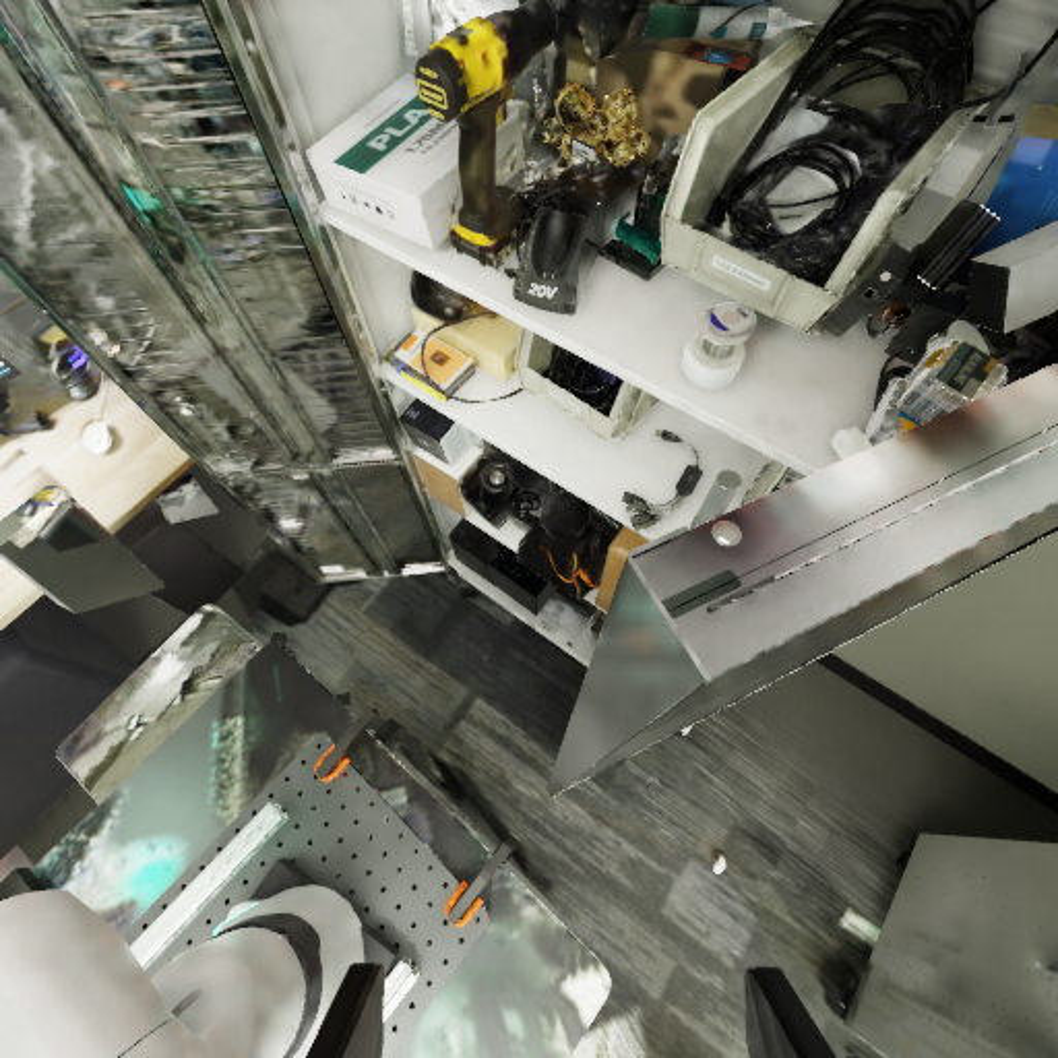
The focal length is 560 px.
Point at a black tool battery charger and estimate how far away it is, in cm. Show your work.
Position in the image: (540, 286)
Edges: (522, 249), (590, 272)
Size in the image = √((590 - 522)² + (272 - 249)²) = 72 px
Real size ≈ 8.5 cm
Depth = focal length × real size / size in the image = 560 × 8.5 / 72 = 66.1 cm
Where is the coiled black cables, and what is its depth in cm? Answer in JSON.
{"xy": [949, 94], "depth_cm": 55.3}
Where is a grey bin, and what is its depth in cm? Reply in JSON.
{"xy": [730, 118], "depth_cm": 56.2}
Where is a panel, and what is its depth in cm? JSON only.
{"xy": [792, 587], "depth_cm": 10.4}
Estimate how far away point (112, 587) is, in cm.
114.5
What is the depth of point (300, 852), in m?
0.668
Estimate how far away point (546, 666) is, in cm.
185.4
